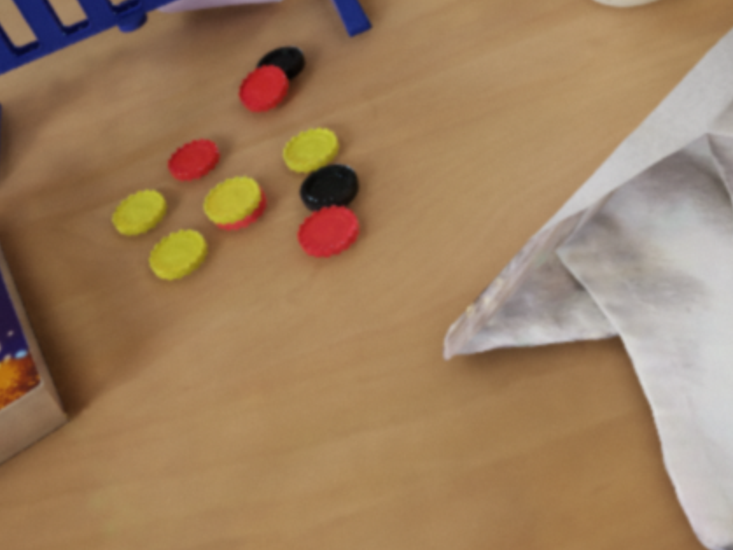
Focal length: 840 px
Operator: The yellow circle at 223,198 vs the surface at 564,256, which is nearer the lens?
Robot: The surface at 564,256 is closer.
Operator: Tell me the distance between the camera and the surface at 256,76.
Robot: That's 52.8 cm.
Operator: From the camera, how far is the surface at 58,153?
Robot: About 55.4 cm from the camera.
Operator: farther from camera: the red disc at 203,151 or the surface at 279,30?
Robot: It would be the surface at 279,30.
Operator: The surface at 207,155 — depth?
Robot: Around 49.9 cm.
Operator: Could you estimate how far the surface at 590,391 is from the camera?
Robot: It's 32.7 cm away.
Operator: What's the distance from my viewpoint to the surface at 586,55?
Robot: 46.9 cm or so.
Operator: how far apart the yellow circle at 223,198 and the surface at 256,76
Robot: The distance is about 10.9 cm.
